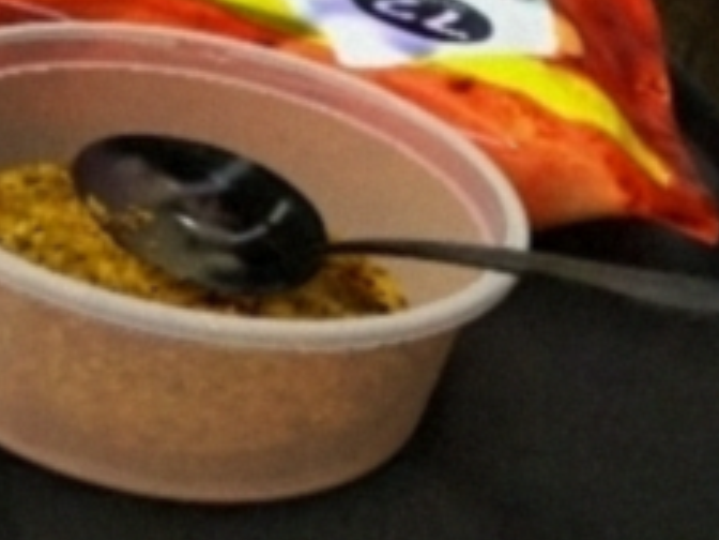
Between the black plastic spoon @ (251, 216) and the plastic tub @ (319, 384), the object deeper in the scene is the black plastic spoon.
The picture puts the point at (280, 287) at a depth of 33.7 centimetres.
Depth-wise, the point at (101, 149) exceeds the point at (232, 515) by 6.1 centimetres.
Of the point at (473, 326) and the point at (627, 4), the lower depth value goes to the point at (473, 326).
